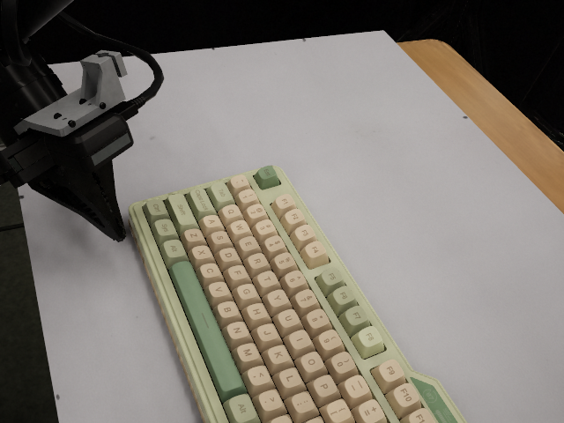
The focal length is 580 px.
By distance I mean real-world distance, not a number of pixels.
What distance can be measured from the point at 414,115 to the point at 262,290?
33.8cm

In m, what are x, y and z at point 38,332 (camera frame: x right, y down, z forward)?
(-0.497, 0.247, 1.192)

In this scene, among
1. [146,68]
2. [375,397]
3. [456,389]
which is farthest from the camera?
[146,68]

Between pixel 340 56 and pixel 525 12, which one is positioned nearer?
pixel 340 56

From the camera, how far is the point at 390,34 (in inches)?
74.60

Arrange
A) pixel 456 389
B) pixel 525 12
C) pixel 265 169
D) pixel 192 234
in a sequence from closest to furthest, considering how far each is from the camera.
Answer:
pixel 456 389, pixel 192 234, pixel 265 169, pixel 525 12

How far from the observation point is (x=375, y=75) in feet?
2.40

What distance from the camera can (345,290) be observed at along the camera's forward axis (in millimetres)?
441

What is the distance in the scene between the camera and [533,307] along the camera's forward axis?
1.653 ft

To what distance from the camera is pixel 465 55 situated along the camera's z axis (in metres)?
1.76

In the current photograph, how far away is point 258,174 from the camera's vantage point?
1.716 ft

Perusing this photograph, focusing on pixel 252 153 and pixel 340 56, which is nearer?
pixel 252 153

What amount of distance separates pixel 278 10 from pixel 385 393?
1.56 metres

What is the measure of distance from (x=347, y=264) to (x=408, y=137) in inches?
8.20

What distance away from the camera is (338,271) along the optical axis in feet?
1.48

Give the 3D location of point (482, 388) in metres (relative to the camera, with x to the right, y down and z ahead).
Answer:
(0.152, 0.134, 0.443)

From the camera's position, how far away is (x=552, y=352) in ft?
1.55

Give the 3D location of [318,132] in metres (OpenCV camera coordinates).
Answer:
(0.040, -0.086, 0.637)

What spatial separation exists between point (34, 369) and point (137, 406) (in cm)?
84.7

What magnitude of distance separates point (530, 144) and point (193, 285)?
47.1cm

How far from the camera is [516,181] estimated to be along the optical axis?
62.1 centimetres

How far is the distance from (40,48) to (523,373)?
152.5 cm

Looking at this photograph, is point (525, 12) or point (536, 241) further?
point (525, 12)
